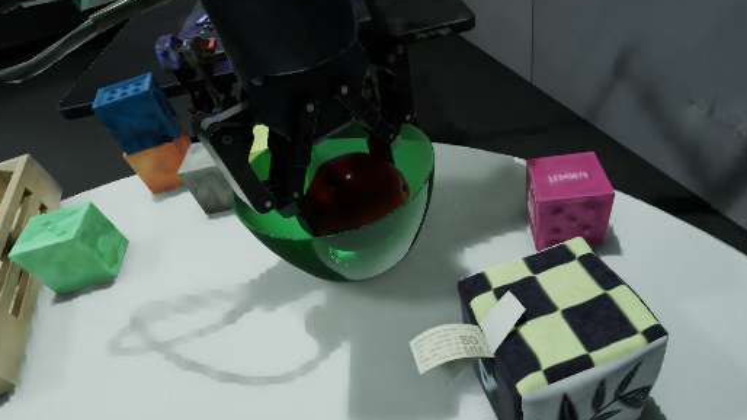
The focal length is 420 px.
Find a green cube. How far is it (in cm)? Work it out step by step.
Location: (66, 265)
Edges: (32, 216), (114, 278)
Size in pixels = √((114 - 32)² + (278 - 216)²) = 103 px
Real size ≈ 9.1 cm
Distance = focal length × real size / size in pixels = 420 × 9.1 / 103 = 37.1 cm
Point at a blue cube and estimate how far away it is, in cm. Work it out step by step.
Location: (140, 115)
Edges: (124, 81), (148, 149)
Size in pixels = √((148 - 124)² + (149 - 81)²) = 72 px
Real size ≈ 7.4 cm
Distance = focal length × real size / size in pixels = 420 × 7.4 / 72 = 43.2 cm
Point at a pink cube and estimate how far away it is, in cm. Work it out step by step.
Location: (579, 195)
Edges: (526, 204), (614, 196)
Size in pixels = √((614 - 526)² + (204 - 196)²) = 88 px
Real size ≈ 6.9 cm
Distance = focal length × real size / size in pixels = 420 × 6.9 / 88 = 32.9 cm
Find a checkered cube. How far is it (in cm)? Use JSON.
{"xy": [582, 369], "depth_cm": 18.4}
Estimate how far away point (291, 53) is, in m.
0.21
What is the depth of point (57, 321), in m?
0.36
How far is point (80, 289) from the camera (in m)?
0.39
